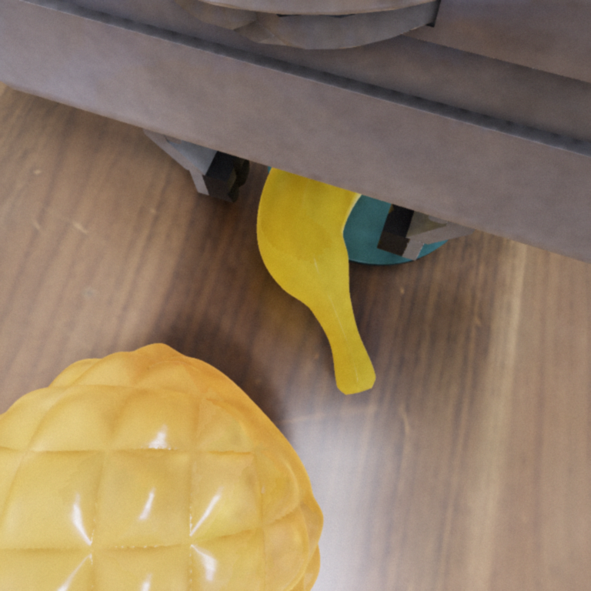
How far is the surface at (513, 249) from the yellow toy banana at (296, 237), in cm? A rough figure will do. About 10 centimetres.
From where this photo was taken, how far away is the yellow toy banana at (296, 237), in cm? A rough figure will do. About 16 centimetres.
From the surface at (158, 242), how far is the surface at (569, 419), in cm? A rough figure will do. About 17 centimetres.
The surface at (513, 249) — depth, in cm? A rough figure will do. About 21 centimetres.
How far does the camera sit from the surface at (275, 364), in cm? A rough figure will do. About 18 centimetres.
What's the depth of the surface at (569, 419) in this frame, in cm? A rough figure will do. About 19 centimetres.
